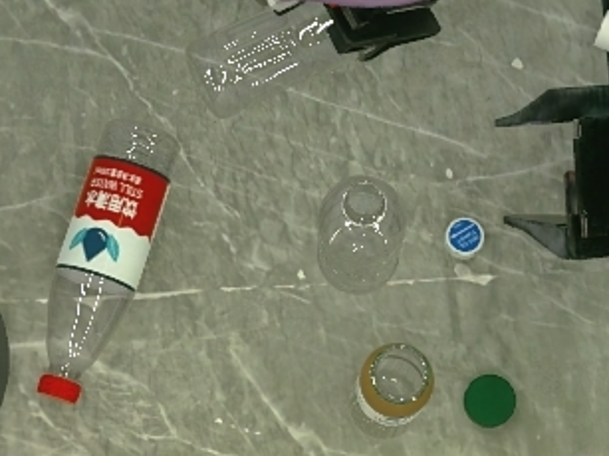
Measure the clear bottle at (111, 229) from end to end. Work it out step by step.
Real span ≈ 20.3 cm
Opposite edges: (61, 380), (147, 123)
Span in pixels = √((147 − 61)² + (380 − 123)²) = 271 px
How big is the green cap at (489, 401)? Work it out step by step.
Real span ≈ 4.1 cm
Opposite edges: (462, 401), (515, 401)
Span in pixels = 515 − 462 = 53 px
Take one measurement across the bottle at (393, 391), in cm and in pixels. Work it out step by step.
Real span ≈ 5.0 cm
Opposite edges: (359, 374), (424, 407)
Span in pixels = √((424 − 359)² + (407 − 374)²) = 73 px
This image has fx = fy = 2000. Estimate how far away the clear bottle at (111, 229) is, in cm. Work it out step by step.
Distance = focal length × real span / span in pixels = 2000 × 20.3 / 271 = 149.8 cm
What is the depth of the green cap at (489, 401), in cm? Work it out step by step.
Distance = focal length × real span / span in pixels = 2000 × 4.1 / 53 = 154.7 cm
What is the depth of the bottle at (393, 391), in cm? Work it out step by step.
Distance = focal length × real span / span in pixels = 2000 × 5.0 / 73 = 137.0 cm
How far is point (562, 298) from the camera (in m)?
1.550
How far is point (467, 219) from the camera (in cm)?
155.3
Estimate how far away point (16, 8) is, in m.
1.617
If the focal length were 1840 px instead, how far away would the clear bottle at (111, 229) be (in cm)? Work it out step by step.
Distance = focal length × real span / span in pixels = 1840 × 20.3 / 271 = 137.8 cm
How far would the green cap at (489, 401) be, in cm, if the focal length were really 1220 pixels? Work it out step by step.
Distance = focal length × real span / span in pixels = 1220 × 4.1 / 53 = 94.4 cm
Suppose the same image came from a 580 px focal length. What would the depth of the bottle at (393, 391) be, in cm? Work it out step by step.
Distance = focal length × real span / span in pixels = 580 × 5.0 / 73 = 39.7 cm
